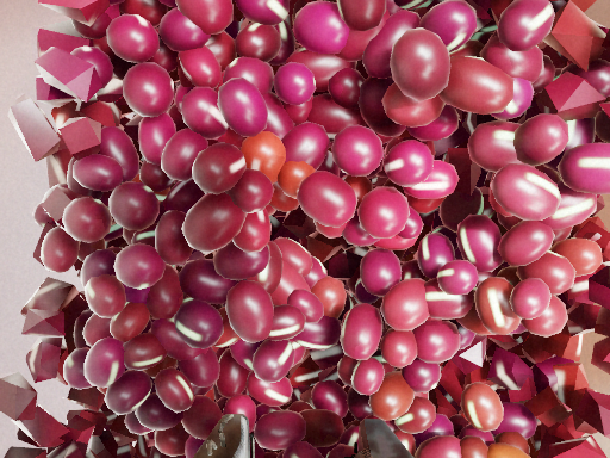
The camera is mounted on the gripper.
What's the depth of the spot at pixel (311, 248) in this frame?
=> Approx. 11.5 centimeters.
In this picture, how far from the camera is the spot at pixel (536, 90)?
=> Approx. 8.2 centimeters.
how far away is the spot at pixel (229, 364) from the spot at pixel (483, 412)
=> Approx. 4.0 centimeters.
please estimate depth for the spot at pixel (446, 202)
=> Approx. 9.6 centimeters.
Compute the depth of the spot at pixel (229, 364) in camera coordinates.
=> Approx. 10.8 centimeters.
